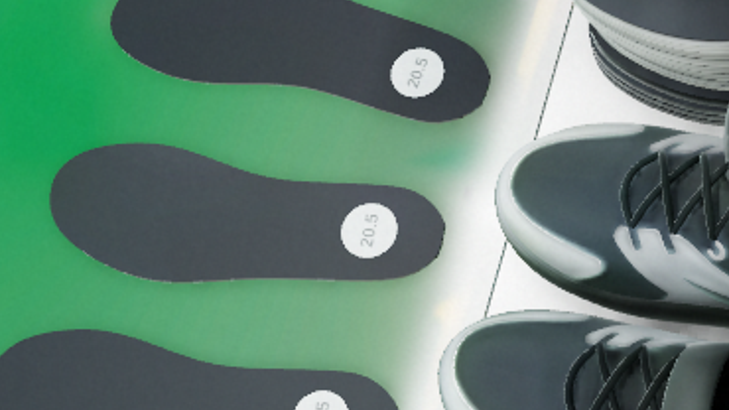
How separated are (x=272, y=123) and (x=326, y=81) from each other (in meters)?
0.037

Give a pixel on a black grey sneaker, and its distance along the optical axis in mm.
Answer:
(655, 239), 807 mm

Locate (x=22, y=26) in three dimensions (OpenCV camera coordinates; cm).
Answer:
(-19.6, -10.3, 104.3)

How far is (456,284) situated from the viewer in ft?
3.028

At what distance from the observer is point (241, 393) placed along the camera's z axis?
929 millimetres

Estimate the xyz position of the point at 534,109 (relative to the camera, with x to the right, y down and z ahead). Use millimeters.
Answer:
(90, -50, 945)

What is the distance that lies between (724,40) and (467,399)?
0.665 ft

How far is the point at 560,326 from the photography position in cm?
82.3

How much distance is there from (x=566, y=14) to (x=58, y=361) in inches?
12.85

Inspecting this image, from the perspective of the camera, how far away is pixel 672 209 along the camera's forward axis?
2.617ft

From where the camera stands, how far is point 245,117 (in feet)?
3.239

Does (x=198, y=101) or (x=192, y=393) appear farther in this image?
(x=198, y=101)

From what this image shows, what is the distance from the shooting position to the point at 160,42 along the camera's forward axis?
3.330 feet

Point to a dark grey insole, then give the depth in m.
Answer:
[127, 225], 0.980 m

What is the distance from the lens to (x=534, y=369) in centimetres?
81.2

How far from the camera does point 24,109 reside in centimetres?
102.4

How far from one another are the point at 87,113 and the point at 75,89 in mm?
17
